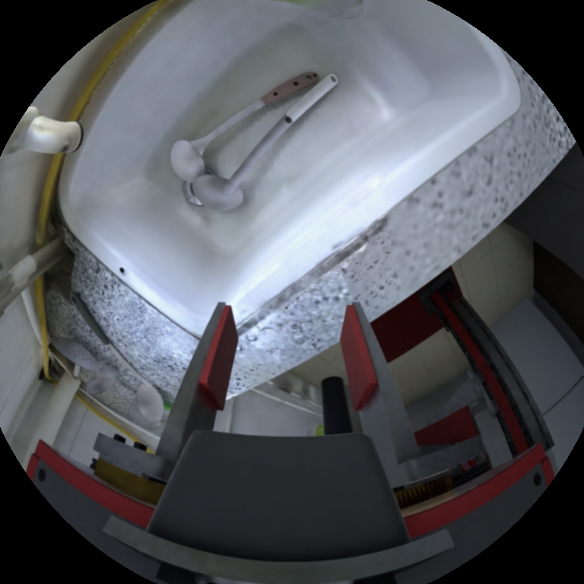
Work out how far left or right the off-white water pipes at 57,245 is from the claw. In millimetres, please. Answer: left: 396
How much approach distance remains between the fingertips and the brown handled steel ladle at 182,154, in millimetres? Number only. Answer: 275
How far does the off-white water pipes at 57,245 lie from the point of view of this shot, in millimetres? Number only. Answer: 217
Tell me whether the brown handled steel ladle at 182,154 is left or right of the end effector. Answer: left
